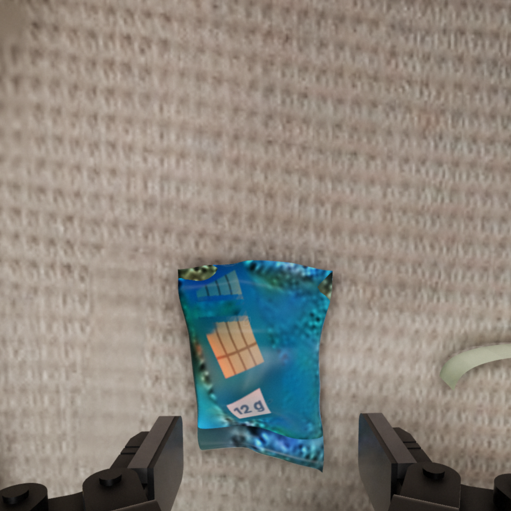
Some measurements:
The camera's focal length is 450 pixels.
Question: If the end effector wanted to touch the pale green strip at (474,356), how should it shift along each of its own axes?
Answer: Shift 9.1cm right, 1.5cm up and 5.1cm forward.

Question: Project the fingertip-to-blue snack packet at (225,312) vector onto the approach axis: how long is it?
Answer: Looks like 4.7cm.

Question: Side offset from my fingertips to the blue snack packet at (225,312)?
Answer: It comes to 1.8cm left.

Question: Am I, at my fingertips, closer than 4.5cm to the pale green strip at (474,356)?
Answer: No

